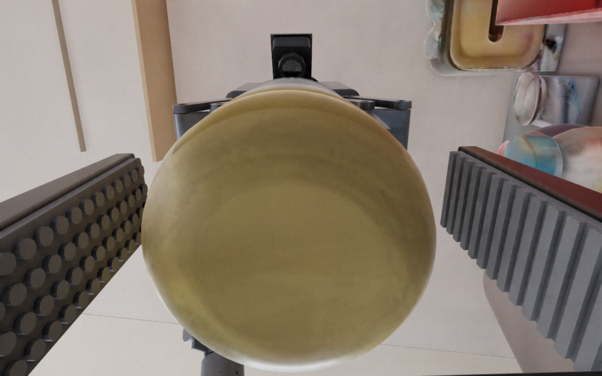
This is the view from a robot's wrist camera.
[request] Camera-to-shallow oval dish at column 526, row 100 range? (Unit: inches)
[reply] 20.3 in.
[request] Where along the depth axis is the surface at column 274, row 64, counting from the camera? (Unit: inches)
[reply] 8.5 in.
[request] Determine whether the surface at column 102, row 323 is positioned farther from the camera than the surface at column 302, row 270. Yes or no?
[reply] Yes.
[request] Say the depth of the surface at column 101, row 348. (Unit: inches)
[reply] 37.3 in.
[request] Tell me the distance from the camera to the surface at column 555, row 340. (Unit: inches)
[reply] 2.1 in.
